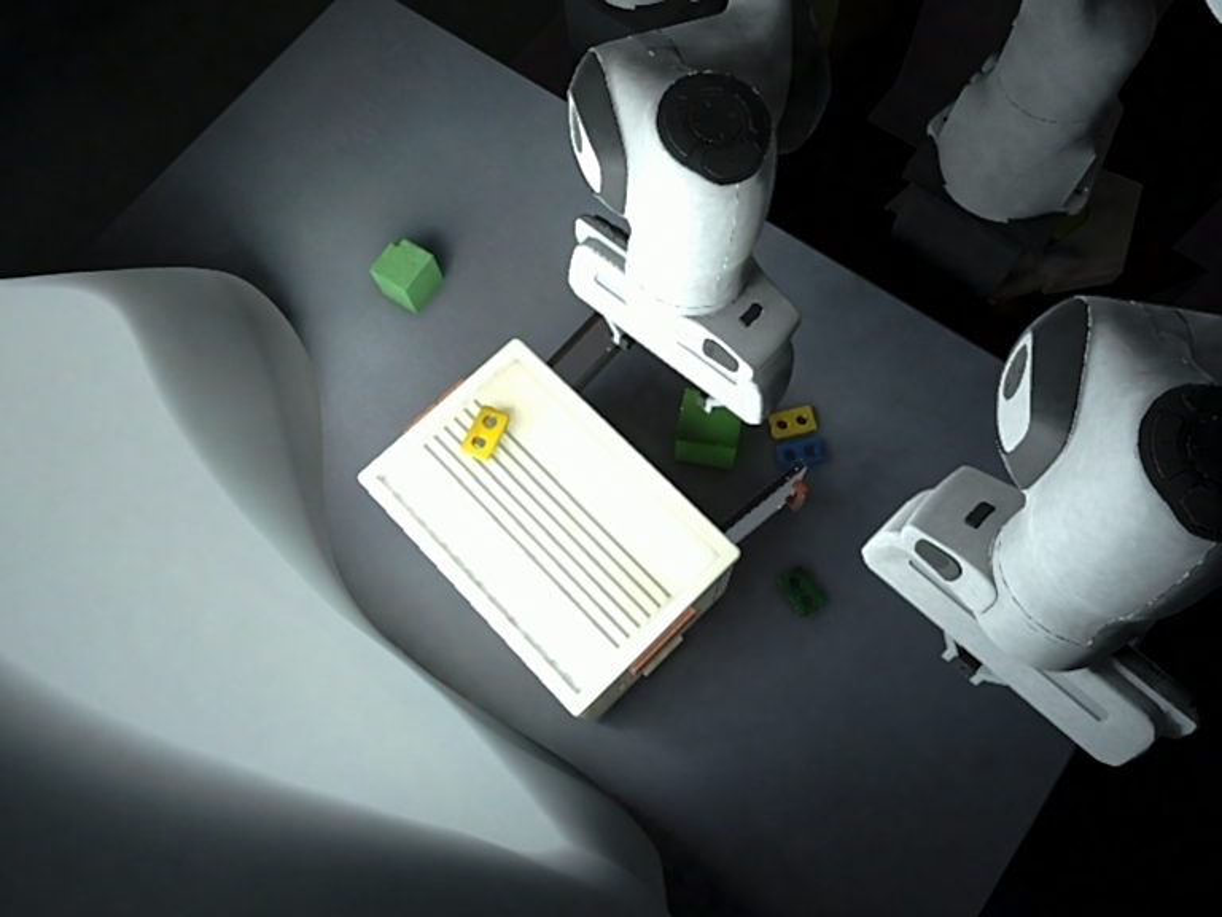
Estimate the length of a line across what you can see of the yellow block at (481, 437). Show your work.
Physical size ≈ 4.6 cm
Edge pixels: (472, 456), (497, 409)
Size in pixels = √((497 − 472)² + (456 − 409)²) = 53 px
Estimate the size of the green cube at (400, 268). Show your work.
Physical size ≈ 7.1 cm
Edge pixels: (381, 254), (434, 294)
Size in pixels = √((434 − 381)² + (294 − 254)²) = 66 px
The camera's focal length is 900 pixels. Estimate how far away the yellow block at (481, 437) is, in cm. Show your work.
Distance from the camera = focal length × physical size ÷ size in pixels = 900 × 4.6 ÷ 53 = 78.1 cm
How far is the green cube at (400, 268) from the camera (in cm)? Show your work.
Distance from the camera = focal length × physical size ÷ size in pixels = 900 × 7.1 ÷ 66 = 96.8 cm
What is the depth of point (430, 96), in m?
1.087
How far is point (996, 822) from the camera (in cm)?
80.5
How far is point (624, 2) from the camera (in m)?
1.081
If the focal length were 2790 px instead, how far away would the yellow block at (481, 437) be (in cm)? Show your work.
Distance from the camera = focal length × physical size ÷ size in pixels = 2790 × 4.6 ÷ 53 = 242.2 cm
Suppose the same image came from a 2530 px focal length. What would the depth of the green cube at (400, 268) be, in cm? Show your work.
Distance from the camera = focal length × physical size ÷ size in pixels = 2530 × 7.1 ÷ 66 = 272.2 cm
